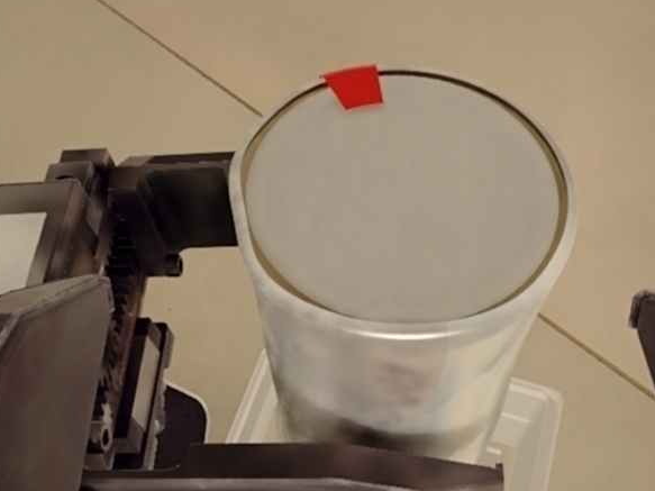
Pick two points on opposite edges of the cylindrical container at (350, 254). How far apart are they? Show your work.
True size ≈ 4.5 cm
Endpoints: (238, 242), (557, 278)
Apparent size = sqrt((557 - 238)^2 + (278 - 242)^2) = 321 px
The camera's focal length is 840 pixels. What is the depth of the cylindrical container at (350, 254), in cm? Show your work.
Distance = focal length * true size / apparent size = 840 * 4.5 / 321 = 11.8 cm
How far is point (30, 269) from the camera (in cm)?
14.2
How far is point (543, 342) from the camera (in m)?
0.33
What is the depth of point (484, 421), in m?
0.15
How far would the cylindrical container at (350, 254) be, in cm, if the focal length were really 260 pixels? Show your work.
Distance = focal length * true size / apparent size = 260 * 4.5 / 321 = 3.6 cm
